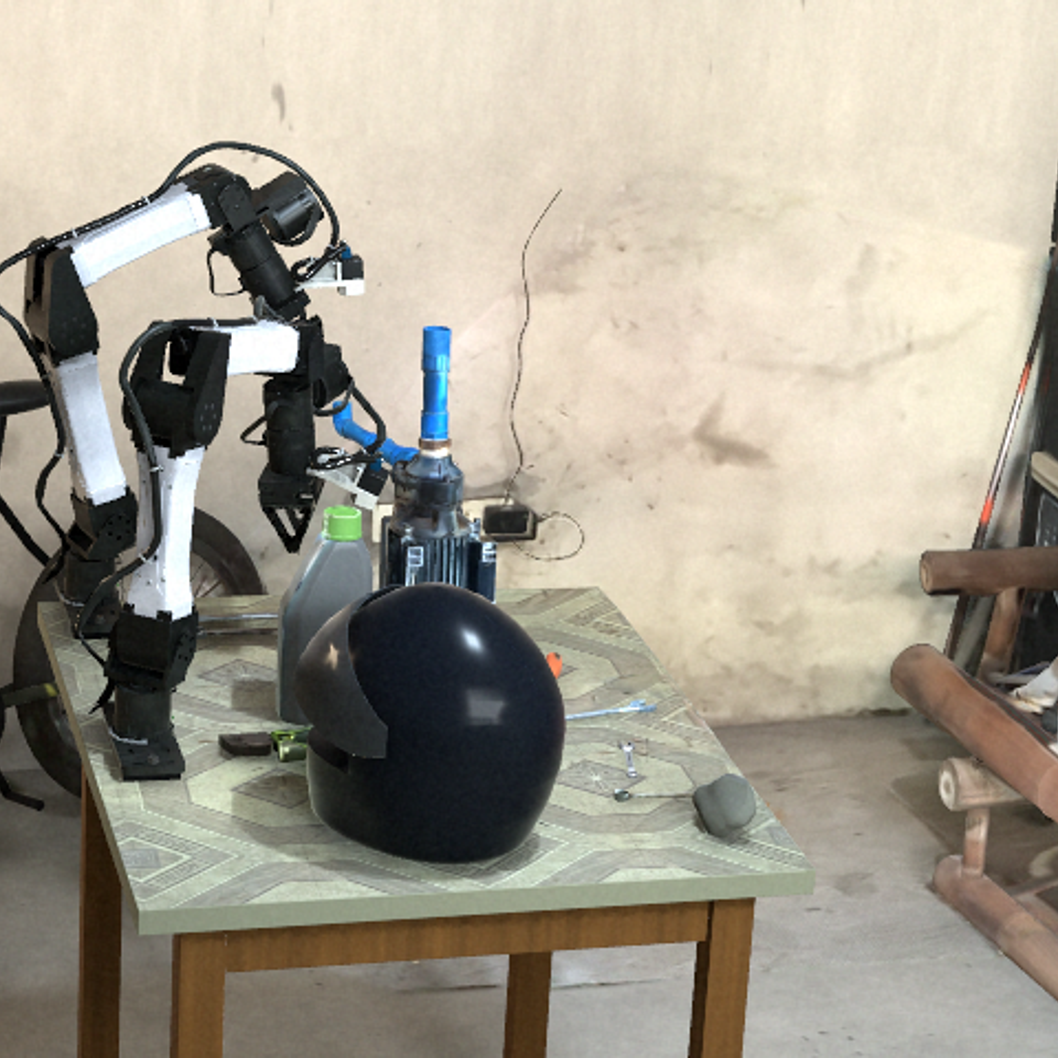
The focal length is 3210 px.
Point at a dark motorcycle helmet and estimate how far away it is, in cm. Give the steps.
Location: (437, 686)
Endpoints: (412, 585), (453, 863)
Apparent span = √((453 - 412)² + (863 - 585)²) = 281 px
Actual span ≈ 29.4 cm
Depth = focal length × actual span / apparent span = 3210 × 29.4 / 281 = 335.9 cm
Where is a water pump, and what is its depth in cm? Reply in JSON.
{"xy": [424, 536], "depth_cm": 384.8}
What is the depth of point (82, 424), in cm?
391.1
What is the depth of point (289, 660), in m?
3.69
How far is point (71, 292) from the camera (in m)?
3.83
